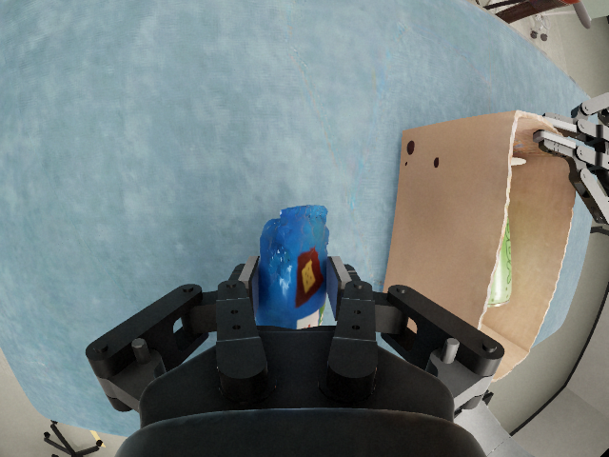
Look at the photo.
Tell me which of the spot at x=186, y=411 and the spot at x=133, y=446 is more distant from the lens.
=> The spot at x=186, y=411
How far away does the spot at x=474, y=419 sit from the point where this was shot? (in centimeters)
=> 43.6 cm
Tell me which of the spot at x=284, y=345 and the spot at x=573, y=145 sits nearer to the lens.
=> The spot at x=284, y=345
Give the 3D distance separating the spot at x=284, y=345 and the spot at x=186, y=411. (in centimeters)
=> 3.6 cm
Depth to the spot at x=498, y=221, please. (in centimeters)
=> 14.7 cm
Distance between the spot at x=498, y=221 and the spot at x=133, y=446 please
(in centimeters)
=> 19.8 cm
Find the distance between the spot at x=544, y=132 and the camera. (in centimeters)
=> 14.7 cm
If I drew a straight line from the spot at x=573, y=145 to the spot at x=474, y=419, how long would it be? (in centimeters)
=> 62.5 cm
